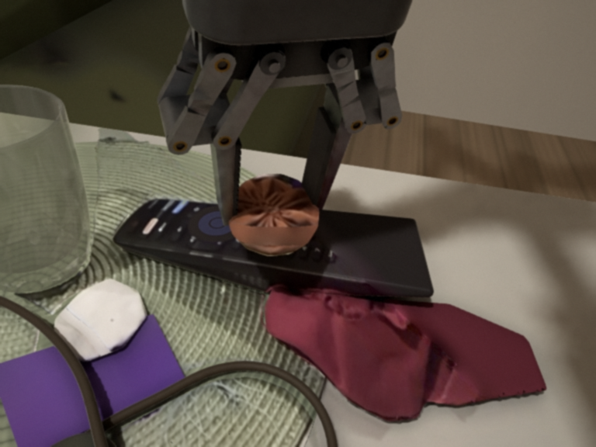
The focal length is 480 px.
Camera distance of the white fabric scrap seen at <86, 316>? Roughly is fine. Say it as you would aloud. eleven inches
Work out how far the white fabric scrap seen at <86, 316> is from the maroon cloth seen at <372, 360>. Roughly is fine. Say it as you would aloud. seven inches
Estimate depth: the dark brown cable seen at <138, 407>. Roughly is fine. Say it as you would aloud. ten inches
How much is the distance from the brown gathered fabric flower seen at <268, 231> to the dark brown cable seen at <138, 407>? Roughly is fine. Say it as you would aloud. four inches
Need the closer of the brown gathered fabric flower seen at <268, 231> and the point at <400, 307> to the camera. the brown gathered fabric flower seen at <268, 231>
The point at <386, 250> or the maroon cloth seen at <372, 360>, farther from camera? the point at <386, 250>
